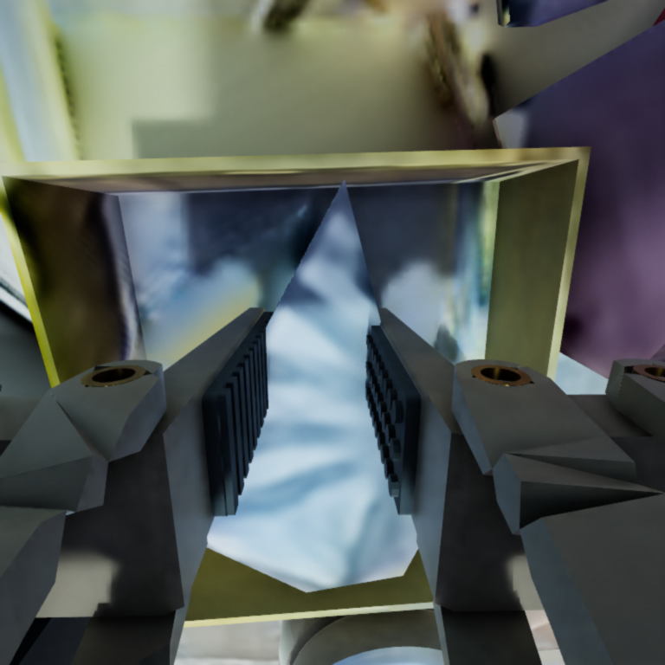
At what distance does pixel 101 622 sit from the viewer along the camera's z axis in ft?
0.14

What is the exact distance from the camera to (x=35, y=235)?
87 millimetres

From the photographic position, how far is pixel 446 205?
126 mm

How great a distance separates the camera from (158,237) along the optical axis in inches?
4.98

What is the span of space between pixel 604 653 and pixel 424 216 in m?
0.12

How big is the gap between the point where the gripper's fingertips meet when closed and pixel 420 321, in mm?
50

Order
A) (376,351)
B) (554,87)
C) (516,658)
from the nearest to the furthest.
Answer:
(516,658) → (376,351) → (554,87)

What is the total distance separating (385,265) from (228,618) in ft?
0.41

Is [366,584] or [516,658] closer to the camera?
[516,658]

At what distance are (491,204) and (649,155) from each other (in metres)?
0.05

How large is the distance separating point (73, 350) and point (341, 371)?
0.07m

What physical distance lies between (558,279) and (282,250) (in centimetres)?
8.2

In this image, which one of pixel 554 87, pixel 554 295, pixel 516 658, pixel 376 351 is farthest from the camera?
pixel 554 87

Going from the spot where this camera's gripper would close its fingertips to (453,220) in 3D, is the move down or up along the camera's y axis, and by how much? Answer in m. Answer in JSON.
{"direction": "up", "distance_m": 0.042}

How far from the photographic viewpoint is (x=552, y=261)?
0.10 meters

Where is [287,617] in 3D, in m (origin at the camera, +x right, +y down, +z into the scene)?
(-0.014, 0.091, 0.120)

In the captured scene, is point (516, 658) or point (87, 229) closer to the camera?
point (516, 658)

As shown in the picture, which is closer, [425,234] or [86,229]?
[86,229]

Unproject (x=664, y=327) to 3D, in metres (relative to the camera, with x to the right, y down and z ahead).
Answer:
(0.116, -0.002, 0.132)

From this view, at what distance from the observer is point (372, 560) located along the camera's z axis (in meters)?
0.10

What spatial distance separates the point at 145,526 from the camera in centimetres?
3.9

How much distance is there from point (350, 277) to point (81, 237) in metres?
0.08

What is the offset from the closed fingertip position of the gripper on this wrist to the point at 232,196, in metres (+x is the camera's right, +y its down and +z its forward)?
(-0.029, -0.048, 0.021)

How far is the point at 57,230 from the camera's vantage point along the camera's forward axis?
94mm

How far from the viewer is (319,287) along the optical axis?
83 millimetres

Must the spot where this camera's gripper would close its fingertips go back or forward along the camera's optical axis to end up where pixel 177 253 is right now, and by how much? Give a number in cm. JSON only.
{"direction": "forward", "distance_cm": 2.6}

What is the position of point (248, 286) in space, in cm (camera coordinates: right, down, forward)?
(-2.9, -1.6, 13.1)
